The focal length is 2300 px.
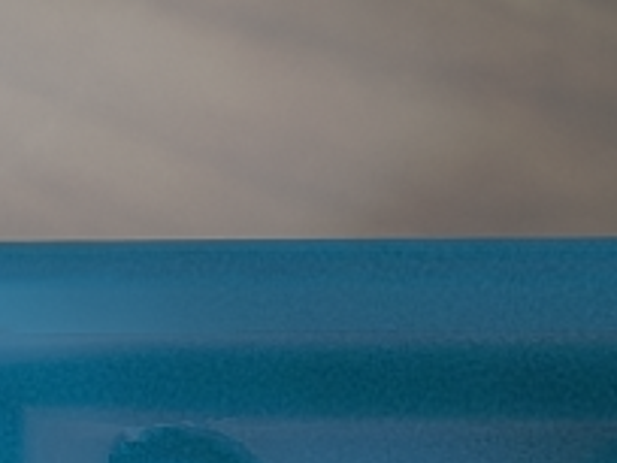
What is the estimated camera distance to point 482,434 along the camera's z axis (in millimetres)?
85

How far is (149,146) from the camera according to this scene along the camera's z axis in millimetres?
191

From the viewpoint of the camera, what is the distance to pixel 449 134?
0.19 meters

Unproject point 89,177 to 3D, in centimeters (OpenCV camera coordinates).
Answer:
(-1.8, -0.5, 19.1)

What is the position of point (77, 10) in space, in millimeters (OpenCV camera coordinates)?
(-19, -18, 191)

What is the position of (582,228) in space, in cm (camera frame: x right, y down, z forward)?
(2.2, 0.0, 19.0)

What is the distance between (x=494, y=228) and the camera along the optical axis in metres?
0.19

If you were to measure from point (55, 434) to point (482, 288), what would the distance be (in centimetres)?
1.7

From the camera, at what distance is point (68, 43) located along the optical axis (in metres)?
0.19

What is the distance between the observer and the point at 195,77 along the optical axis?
19.1cm

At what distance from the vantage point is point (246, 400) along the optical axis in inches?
3.33

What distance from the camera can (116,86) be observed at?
191mm

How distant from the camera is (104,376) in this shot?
84 mm
